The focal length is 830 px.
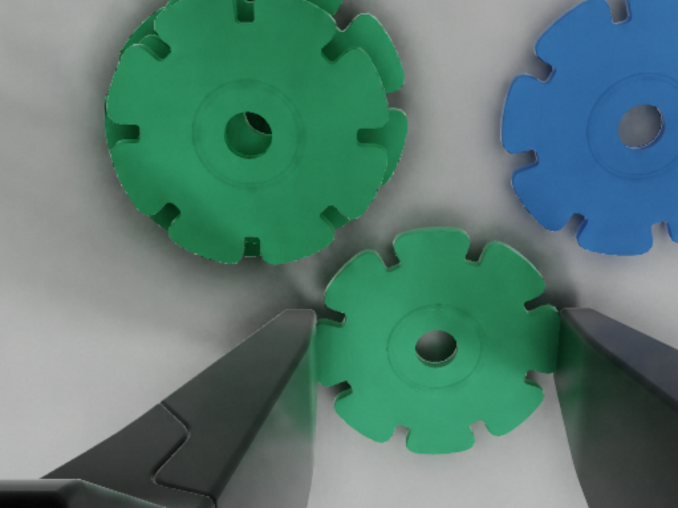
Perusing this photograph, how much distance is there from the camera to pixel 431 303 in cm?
10.8

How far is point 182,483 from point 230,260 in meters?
0.044

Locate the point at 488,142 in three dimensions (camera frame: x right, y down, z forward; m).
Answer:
(0.019, -0.014, 0.103)

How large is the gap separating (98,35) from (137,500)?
0.068 metres

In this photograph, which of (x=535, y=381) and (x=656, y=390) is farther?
(x=535, y=381)

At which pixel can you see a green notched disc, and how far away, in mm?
[377,364], 111 mm

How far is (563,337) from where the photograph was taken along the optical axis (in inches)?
4.21

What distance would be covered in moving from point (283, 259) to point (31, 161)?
0.034 m

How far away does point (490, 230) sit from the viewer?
0.352 feet

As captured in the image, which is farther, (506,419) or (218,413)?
(506,419)

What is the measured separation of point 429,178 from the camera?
10.5 centimetres

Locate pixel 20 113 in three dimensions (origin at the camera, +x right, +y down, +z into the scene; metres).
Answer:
(-0.039, -0.017, 0.103)

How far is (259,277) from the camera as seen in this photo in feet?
0.363

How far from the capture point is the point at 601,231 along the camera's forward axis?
10.5cm

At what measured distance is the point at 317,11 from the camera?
0.301ft

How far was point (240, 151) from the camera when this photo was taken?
100mm
